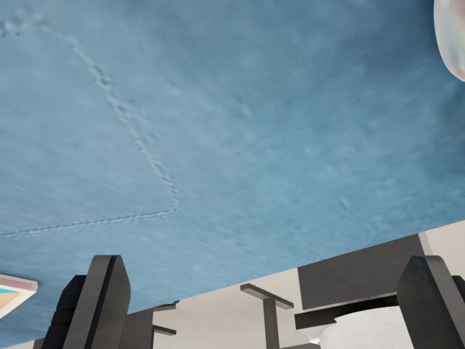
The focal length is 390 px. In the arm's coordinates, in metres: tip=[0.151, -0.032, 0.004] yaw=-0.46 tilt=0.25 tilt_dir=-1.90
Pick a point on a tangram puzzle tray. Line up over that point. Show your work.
Tangram puzzle tray: pixel (28, 291)
Going straight down, the gripper lands at: (251, 95)
Error right in the picture ≈ -0.181 m
Error up in the picture ≈ -0.209 m
Picture right, in the arm's axes = (cos(yaw), sin(yaw)) = (cos(-0.46), sin(-0.46)) = (0.896, -0.444)
Picture up, in the arm's axes = (-sin(yaw), cos(yaw)) = (0.444, 0.896)
Move = error right * picture right + error up * picture up = -0.181 * (0.896, -0.444) + (-0.209) * (0.444, 0.896) = (-0.255, -0.107) m
Target = tip + move = (0.151, -0.032) + (-0.255, -0.107) = (-0.104, -0.139) m
Distance to move = sqrt((-0.255)^2 + (-0.107)^2) = 0.277 m
Lined up to begin with (within 0.02 m)? 0.277 >= 0.02, so no
